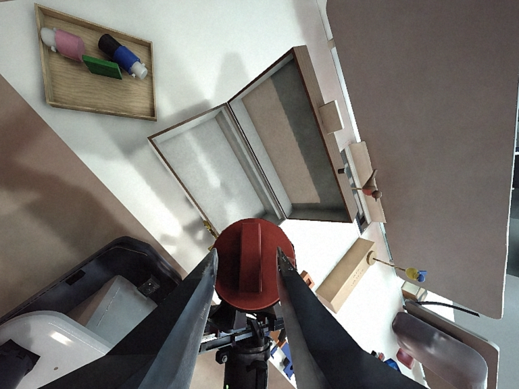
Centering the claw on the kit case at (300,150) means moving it 8.6 centimeters to the right and 0.9 centimeters up.
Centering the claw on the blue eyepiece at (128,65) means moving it 20.3 centimeters to the left and 14.2 centimeters up.
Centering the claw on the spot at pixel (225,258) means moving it 1.5 centimeters to the left and 0.9 centimeters down.
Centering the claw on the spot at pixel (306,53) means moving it 7.2 centimeters to the right and 14.6 centimeters up.
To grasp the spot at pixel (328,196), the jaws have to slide right.
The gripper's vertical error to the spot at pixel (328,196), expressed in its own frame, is 7.8 centimeters down.
